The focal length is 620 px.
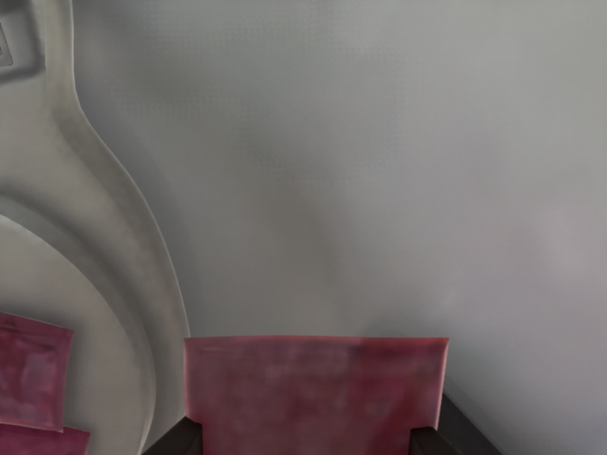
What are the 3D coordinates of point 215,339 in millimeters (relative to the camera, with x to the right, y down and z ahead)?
(-14, 18, 99)

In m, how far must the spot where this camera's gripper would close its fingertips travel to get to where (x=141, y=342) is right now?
0.097

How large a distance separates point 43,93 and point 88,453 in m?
0.116

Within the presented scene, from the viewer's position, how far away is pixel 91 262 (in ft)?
0.610

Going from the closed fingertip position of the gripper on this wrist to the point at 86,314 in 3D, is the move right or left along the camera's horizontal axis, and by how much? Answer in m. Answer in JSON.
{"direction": "left", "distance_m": 0.065}

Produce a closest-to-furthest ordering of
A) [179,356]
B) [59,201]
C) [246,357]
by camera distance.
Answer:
[246,357]
[59,201]
[179,356]

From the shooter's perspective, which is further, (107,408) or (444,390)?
(444,390)

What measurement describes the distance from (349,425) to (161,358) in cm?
12.2

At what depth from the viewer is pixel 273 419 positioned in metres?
0.099

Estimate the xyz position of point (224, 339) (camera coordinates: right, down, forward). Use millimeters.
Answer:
(-13, 18, 99)

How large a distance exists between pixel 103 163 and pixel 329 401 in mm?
122

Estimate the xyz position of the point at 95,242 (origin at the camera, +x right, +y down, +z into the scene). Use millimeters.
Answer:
(-64, 5, 193)

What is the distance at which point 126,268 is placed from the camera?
196mm

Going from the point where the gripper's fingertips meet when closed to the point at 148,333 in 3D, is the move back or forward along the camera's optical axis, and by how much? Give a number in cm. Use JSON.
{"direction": "forward", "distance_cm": 9.2}

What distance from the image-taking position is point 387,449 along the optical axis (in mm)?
101

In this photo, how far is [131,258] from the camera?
7.66 inches

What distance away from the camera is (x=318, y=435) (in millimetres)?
100

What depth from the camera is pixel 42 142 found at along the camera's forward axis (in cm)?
18.1

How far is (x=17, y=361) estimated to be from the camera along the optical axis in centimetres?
17.8

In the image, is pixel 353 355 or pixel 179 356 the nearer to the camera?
pixel 353 355

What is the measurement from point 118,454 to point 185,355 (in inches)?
4.96

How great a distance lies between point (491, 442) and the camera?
0.233 m

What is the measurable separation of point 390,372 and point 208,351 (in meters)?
0.029

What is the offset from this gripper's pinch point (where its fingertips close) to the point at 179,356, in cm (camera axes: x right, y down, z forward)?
(-4.2, 0.5, 9.8)

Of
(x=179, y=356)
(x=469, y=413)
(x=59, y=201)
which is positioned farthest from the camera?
(x=469, y=413)

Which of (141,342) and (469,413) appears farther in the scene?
(469,413)

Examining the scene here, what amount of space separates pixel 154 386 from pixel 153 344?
14 mm
